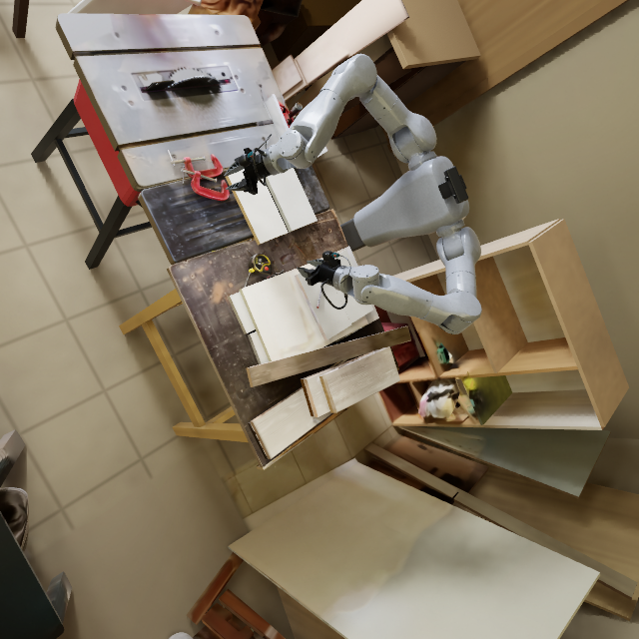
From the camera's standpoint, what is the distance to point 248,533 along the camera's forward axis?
2250mm

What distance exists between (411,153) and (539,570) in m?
1.52

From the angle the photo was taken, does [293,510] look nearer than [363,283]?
No

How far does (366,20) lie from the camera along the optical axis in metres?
2.14

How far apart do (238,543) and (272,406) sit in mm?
1109

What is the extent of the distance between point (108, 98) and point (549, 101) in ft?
7.62

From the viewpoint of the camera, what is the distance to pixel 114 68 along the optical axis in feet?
4.38

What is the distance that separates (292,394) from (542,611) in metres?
1.07

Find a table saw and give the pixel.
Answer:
[160,88]

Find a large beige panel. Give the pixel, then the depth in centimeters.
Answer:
(452, 586), 166.3 centimeters

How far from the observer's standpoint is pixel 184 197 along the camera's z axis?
1.39 meters

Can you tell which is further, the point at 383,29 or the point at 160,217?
the point at 383,29

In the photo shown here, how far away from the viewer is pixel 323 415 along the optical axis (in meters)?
1.51

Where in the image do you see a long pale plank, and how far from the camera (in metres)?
[365,24], 2.146 metres

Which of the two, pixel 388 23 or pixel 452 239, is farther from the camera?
pixel 388 23

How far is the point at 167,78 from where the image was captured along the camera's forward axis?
142.7cm

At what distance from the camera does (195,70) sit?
1.49 m

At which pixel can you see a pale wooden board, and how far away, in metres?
[319,398], 1.467 metres

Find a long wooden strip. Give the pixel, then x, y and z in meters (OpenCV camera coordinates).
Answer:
(345, 350), at (0.091, 0.108, 1.589)

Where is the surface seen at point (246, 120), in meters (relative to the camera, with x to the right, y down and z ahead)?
(-0.250, -0.679, 1.575)

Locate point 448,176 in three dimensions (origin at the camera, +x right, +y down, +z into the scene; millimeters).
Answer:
(392, -435, 1401)

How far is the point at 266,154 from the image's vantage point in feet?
4.24
